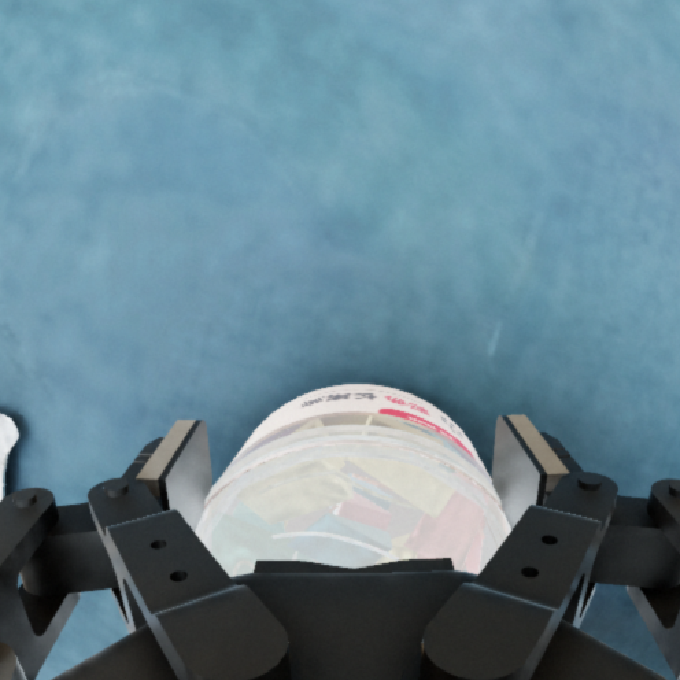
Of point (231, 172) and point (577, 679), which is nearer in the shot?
point (577, 679)

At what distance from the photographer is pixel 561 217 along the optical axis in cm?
21.1

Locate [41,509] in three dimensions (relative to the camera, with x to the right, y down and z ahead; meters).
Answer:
(-0.056, 0.031, 0.094)

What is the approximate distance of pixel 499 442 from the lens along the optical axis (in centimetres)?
14.2

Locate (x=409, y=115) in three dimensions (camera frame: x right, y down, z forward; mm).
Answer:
(27, -87, 210)

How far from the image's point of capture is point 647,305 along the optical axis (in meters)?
0.212

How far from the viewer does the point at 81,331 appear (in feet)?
0.705

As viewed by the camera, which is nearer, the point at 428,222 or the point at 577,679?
the point at 577,679

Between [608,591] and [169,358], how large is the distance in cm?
21.3

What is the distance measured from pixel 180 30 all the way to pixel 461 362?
0.178 meters

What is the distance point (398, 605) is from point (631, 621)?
21.5 centimetres

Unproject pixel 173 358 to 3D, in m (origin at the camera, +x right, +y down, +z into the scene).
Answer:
(-0.064, 0.007, 0.215)

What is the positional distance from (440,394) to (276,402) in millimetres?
63

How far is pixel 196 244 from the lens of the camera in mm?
213

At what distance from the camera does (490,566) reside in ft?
0.233

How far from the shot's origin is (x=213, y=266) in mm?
213

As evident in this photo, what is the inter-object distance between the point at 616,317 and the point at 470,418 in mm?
73

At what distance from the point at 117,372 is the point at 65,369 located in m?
0.024

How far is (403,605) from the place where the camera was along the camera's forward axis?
72mm

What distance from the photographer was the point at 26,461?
21.7 cm
